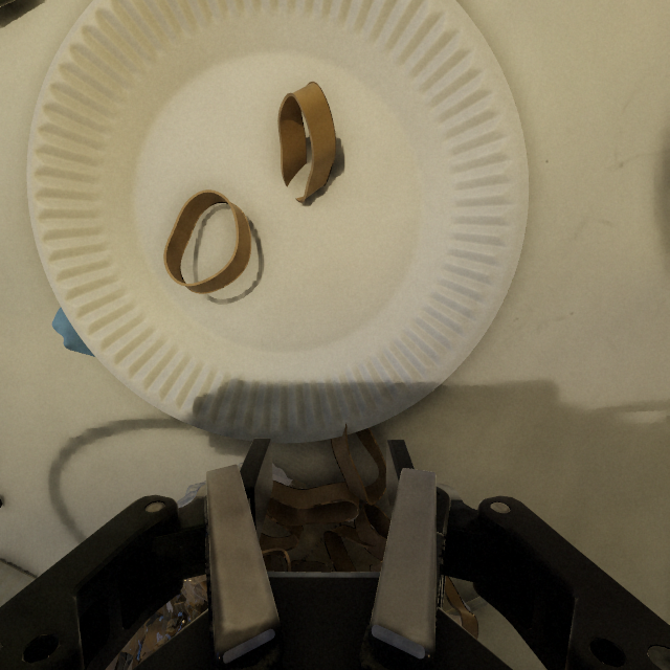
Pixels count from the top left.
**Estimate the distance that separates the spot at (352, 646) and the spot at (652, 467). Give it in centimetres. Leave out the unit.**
23.4

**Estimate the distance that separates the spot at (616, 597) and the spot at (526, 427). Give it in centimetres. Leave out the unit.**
15.3

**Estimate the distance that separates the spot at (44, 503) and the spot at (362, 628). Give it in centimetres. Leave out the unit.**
24.3

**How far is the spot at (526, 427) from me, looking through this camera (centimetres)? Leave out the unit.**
23.7

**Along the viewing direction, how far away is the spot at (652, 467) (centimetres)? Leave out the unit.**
24.1

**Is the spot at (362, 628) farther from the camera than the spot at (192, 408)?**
Nope.

